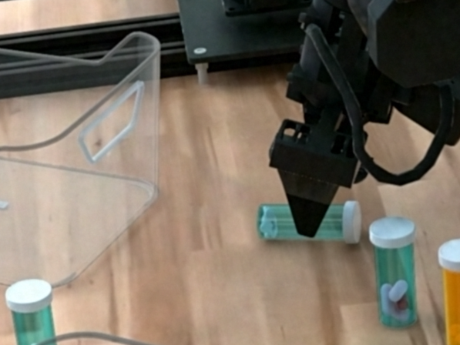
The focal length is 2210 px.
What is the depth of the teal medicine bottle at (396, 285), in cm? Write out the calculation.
True size ≈ 2.2 cm
Edge pixels: (376, 287), (415, 284)
Size in pixels = √((415 - 376)² + (287 - 284)²) = 39 px
Depth = focal length × true size / size in pixels = 2210 × 2.2 / 39 = 124.7 cm
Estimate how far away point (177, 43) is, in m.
1.623
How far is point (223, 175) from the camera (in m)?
1.476
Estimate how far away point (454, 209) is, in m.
1.402
